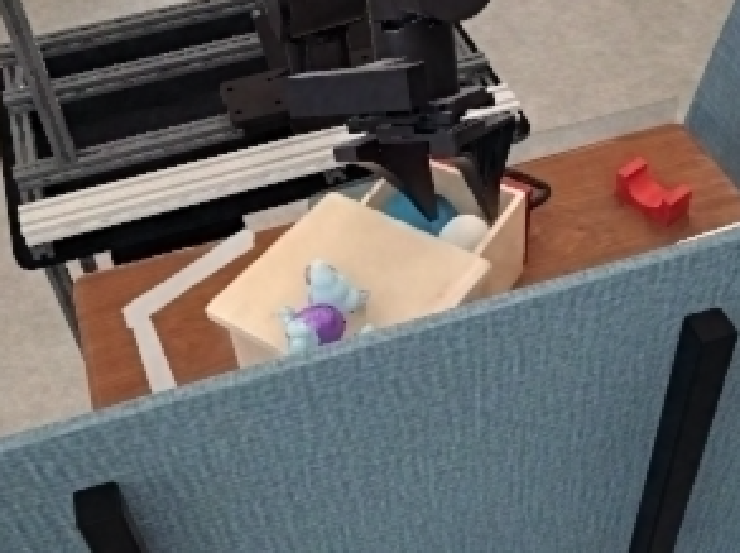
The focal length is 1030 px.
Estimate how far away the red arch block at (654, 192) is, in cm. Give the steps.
Actual span ≈ 6.9 cm
Endpoints: (619, 170), (686, 213)
Apparent span = √((686 − 619)² + (213 − 170)²) = 80 px
Depth = focal length × actual span ÷ apparent span = 1030 × 6.9 ÷ 80 = 88.8 cm
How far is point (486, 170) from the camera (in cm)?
75.6
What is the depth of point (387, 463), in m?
0.532
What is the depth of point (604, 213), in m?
0.913
